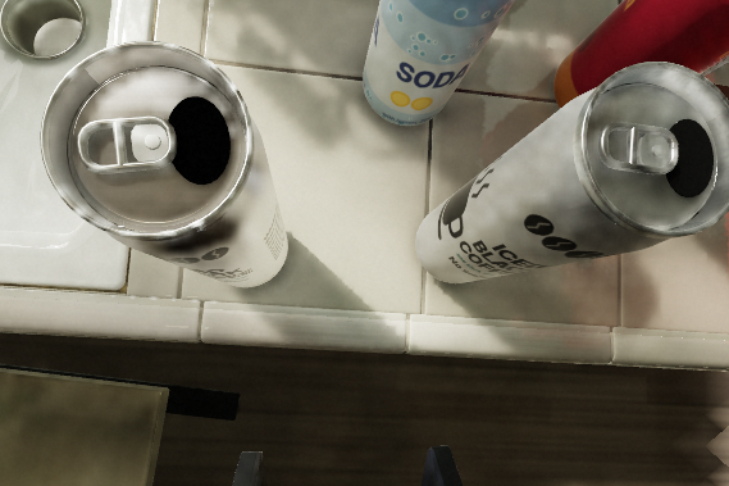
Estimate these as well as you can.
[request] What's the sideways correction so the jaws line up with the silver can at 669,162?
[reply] 9.7 cm right or so.
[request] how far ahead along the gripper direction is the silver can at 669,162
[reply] It's 3.0 cm.
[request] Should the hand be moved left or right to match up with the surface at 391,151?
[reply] Looks like right.
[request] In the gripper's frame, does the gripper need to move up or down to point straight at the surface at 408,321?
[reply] Go down.
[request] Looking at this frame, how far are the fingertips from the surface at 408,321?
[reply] About 14.5 cm straight-line.
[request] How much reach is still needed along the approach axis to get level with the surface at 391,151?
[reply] 19.8 cm ahead.
